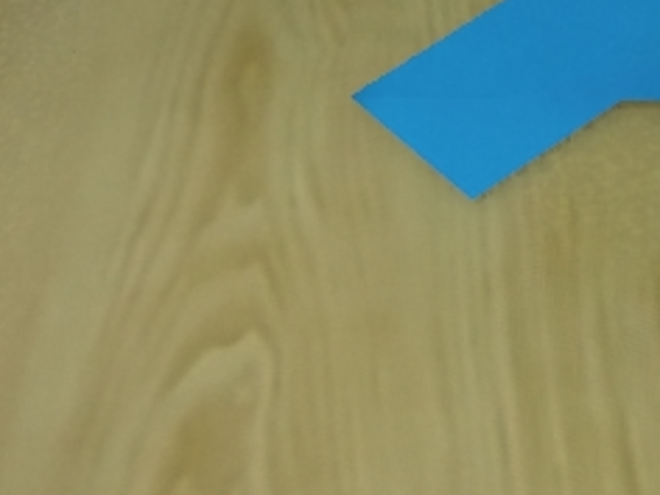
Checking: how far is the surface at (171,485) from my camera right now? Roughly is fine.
28 centimeters

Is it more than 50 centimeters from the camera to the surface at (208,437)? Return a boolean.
false

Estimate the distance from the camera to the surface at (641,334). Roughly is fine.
28 centimeters

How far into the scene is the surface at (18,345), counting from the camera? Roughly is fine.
33 centimeters

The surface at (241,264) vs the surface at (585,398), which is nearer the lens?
the surface at (585,398)

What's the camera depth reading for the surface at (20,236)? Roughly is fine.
37 centimeters

